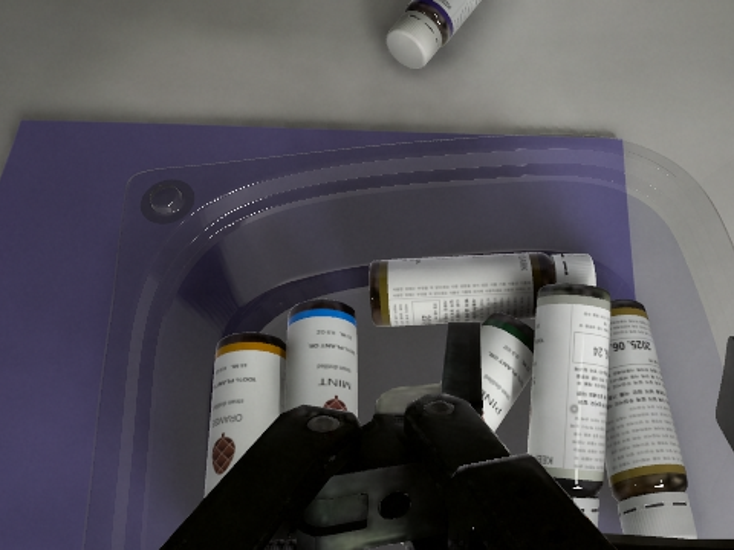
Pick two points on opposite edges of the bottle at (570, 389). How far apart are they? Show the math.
Physical size: about 2.3 cm
Edge pixels: (532, 388), (606, 391)
Apparent size = sqrt((606 - 532)^2 + (391 - 388)^2) = 74 px
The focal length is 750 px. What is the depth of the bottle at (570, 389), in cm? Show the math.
Depth = focal length * physical size / apparent size = 750 * 2.3 / 74 = 23.3 cm
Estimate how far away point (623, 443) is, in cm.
23.0
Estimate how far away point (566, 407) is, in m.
0.224
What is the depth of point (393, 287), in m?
0.254
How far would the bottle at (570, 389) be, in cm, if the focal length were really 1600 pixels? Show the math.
Depth = focal length * physical size / apparent size = 1600 * 2.3 / 74 = 49.7 cm
